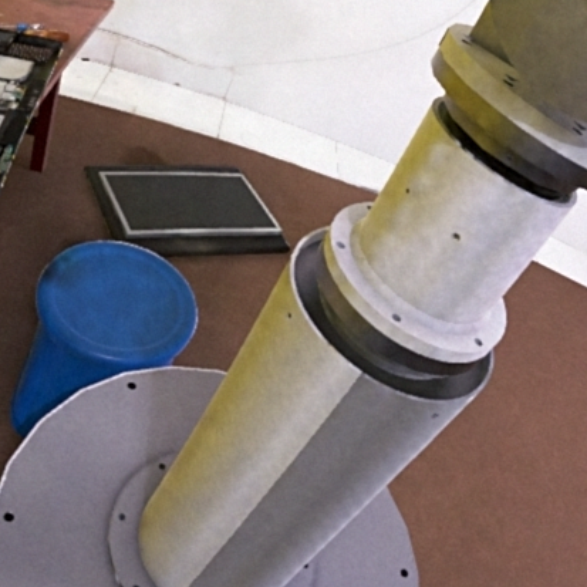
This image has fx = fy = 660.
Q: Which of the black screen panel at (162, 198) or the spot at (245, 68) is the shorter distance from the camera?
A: The black screen panel at (162, 198), I think.
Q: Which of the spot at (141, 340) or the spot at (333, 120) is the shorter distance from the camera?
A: The spot at (141, 340), I think.
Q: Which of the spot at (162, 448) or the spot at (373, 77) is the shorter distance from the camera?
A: The spot at (162, 448), I think.
